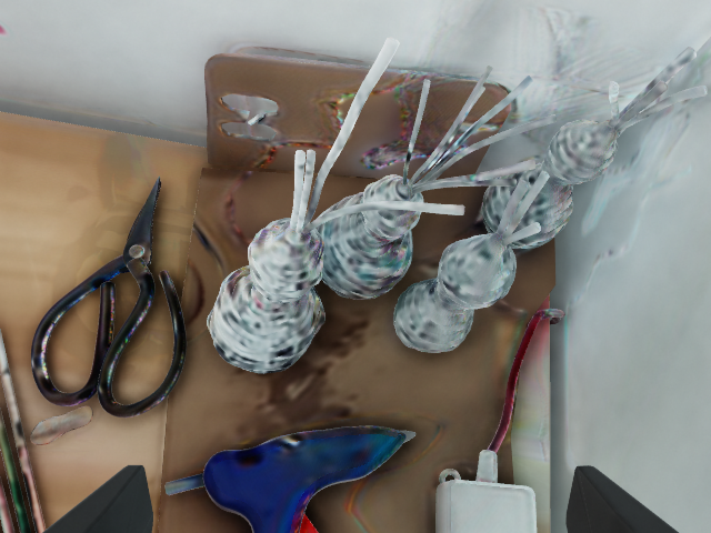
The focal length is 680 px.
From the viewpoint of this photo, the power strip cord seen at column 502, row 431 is 40.4 cm away.
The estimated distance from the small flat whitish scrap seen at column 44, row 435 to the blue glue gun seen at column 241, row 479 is 11.6 cm.
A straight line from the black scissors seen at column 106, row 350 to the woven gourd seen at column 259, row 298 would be 10.7 cm long.
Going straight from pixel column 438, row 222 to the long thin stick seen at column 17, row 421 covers 28.9 cm.
